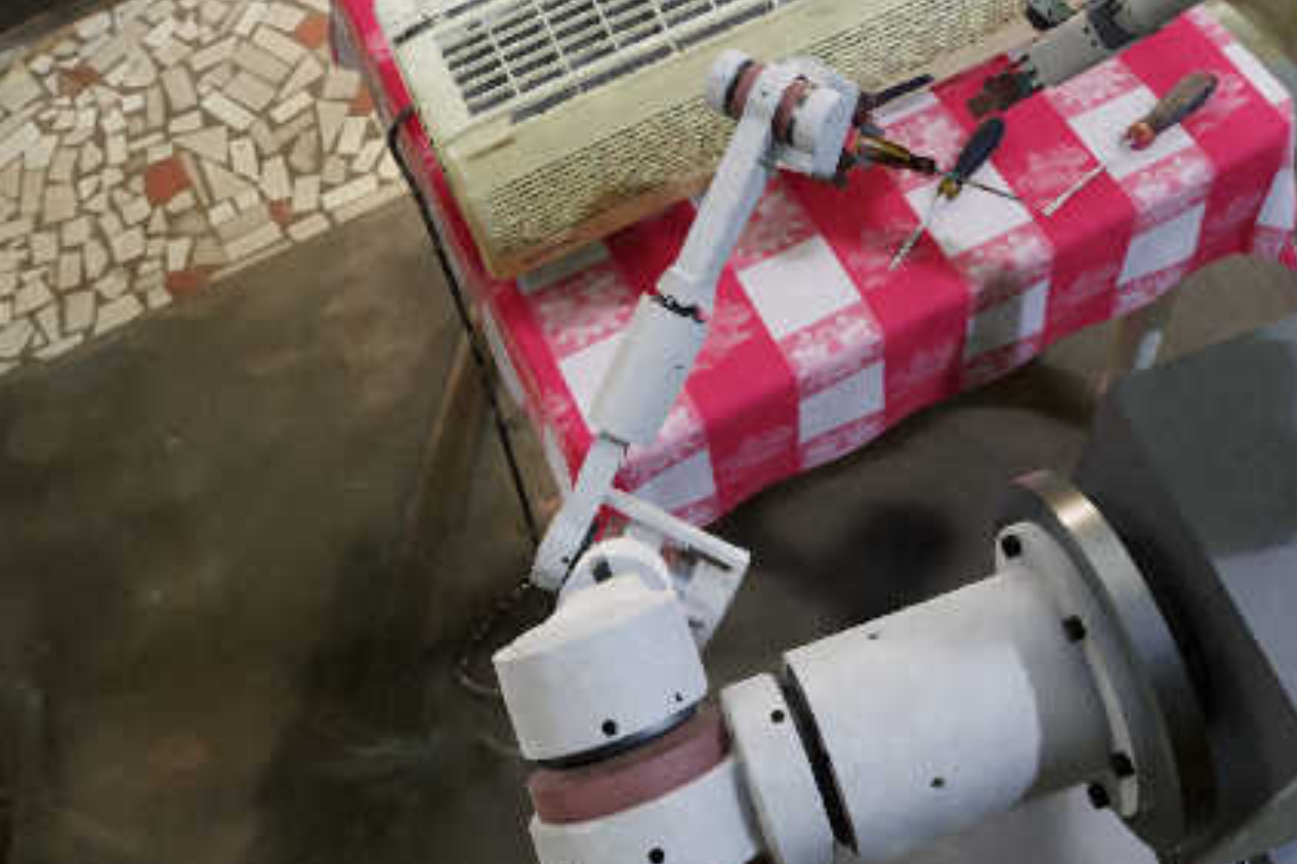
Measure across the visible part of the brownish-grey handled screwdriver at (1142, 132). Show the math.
Actual size ≈ 23.9 cm
Endpoints: (1045, 211), (1217, 73)
Apparent size = √((1217 − 1045)² + (211 − 73)²) = 221 px
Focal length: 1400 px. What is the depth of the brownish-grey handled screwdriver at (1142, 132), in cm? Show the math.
Distance = focal length × actual size / apparent size = 1400 × 23.9 / 221 = 151.4 cm
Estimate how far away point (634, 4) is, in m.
1.27
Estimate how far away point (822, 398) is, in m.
1.39
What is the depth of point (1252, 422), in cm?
57.3
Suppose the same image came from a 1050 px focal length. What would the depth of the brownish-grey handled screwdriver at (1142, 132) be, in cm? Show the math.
Distance = focal length × actual size / apparent size = 1050 × 23.9 / 221 = 113.6 cm
